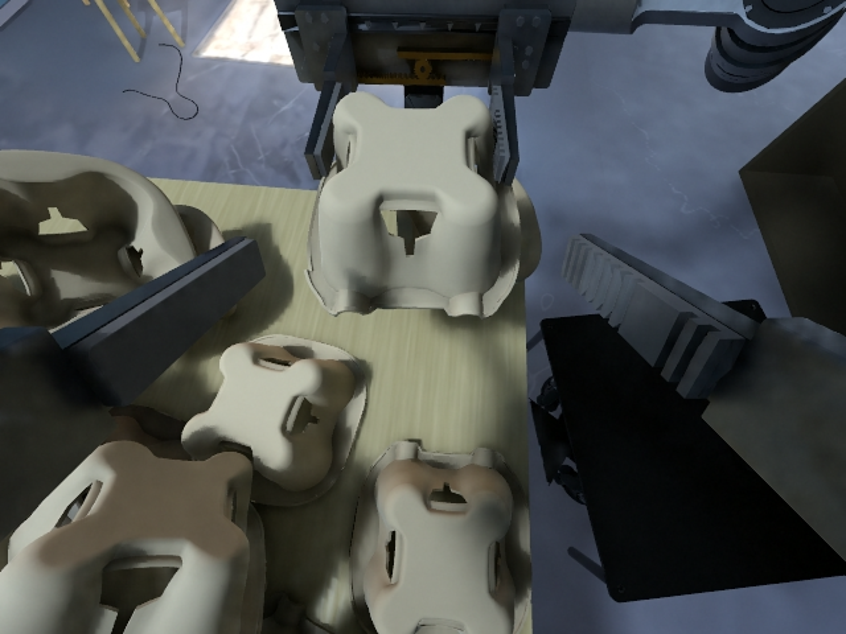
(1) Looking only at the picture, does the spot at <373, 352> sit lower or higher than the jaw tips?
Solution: lower
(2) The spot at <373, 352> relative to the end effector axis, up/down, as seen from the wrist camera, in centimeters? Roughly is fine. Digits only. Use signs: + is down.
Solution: 11
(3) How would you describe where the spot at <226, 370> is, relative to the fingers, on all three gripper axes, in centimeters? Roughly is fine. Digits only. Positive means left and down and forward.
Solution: [11, 9, 5]
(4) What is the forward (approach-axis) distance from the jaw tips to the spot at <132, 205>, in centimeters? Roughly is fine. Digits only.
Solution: 13
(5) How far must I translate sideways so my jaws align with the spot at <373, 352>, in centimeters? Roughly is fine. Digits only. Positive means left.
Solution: 3
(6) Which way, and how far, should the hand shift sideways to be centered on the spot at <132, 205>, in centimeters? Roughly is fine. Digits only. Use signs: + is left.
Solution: 19
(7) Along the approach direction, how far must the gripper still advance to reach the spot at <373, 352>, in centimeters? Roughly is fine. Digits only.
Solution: 10
